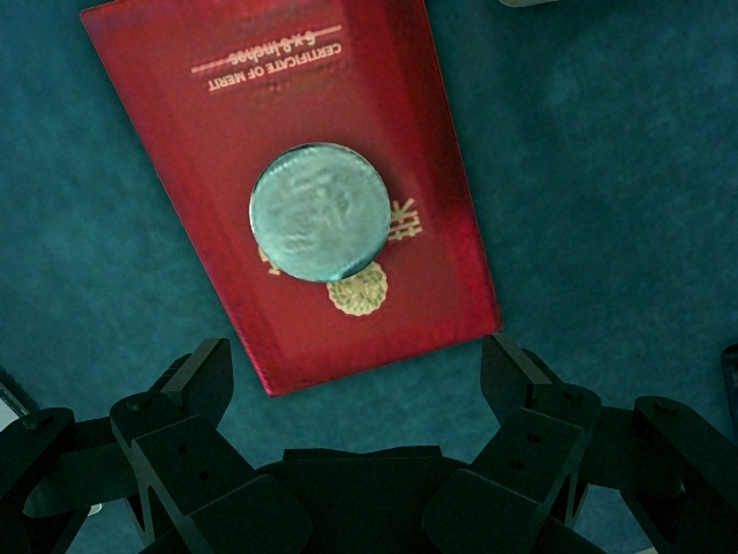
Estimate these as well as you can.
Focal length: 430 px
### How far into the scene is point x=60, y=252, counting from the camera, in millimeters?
Around 248mm

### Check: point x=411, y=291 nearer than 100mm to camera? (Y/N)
N

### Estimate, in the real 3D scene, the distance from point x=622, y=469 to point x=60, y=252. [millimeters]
Around 288mm

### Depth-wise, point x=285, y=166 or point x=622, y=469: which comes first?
Point x=622, y=469

